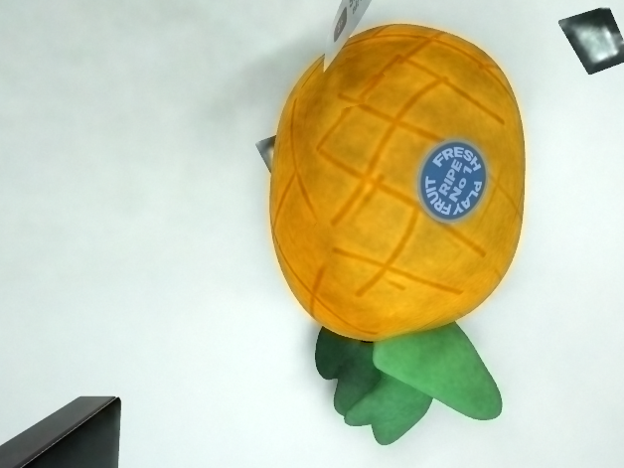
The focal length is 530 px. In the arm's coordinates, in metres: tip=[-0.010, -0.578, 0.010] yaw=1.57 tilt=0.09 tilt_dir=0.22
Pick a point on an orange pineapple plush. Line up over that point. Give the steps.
Orange pineapple plush: at (394, 169)
Where the gripper would land: (365, 335)
Offset right in the picture ~ 0.006 m
Offset up in the picture ~ 0.048 m
Picture right, in the arm's axes = (cos(yaw), sin(yaw)) = (cos(1.57), sin(1.57)) = (0.001, 1.000)
Picture up, in the arm's axes = (-sin(yaw), cos(yaw)) = (-1.000, 0.001)
Move = offset right * picture right + offset up * picture up = 0.006 * (0.001, 1.000) + 0.048 * (-1.000, 0.001) = (-0.048, 0.006) m
New position = tip + move = (-0.010, -0.578) + (-0.048, 0.006) = (-0.058, -0.572) m
Distance to move = sqrt((-0.048)**2 + 0.006**2) = 0.048 m
Lined up to begin with (within 0.02 m)? 0.048 >= 0.02, so no
